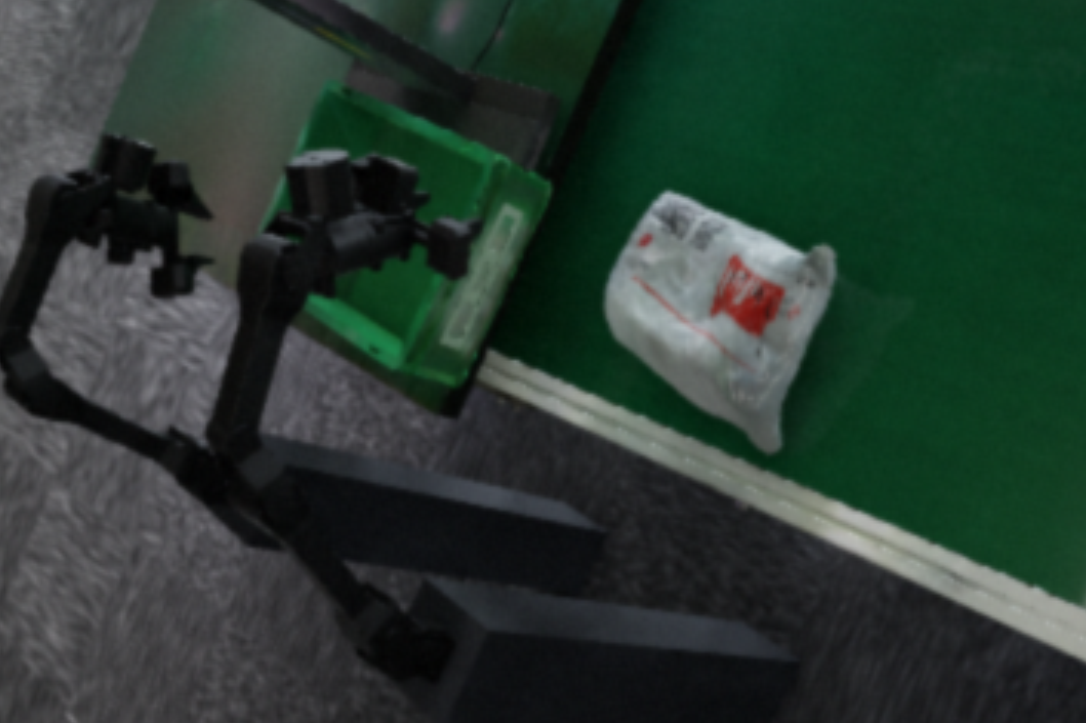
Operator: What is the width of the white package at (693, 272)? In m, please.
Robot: 0.22
